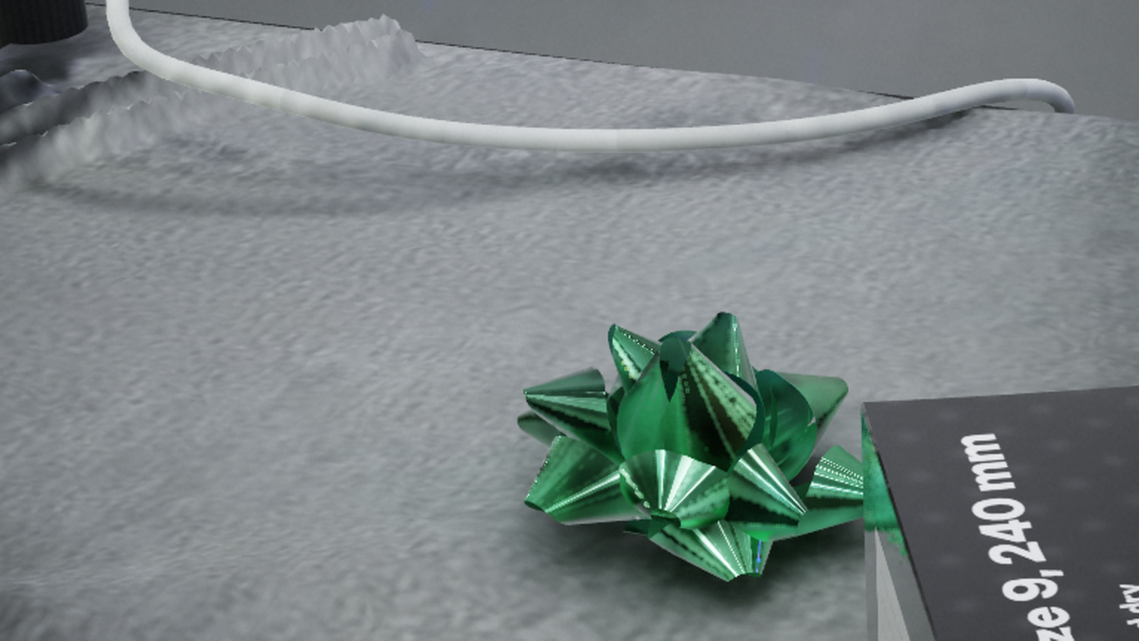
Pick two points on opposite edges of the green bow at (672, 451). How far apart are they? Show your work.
Actual size ≈ 5.2 cm
Edges: (541, 466), (824, 435)
Apparent size = √((824 - 541)² + (466 - 435)²) = 285 px
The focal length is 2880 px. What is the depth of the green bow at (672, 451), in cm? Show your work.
Depth = focal length · actual size / apparent size = 2880 · 5.2 / 285 = 52.5 cm
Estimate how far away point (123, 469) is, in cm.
55.0
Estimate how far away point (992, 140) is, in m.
0.676
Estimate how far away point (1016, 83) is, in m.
0.708
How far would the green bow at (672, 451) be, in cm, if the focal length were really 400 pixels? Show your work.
Depth = focal length · actual size / apparent size = 400 · 5.2 / 285 = 7.3 cm
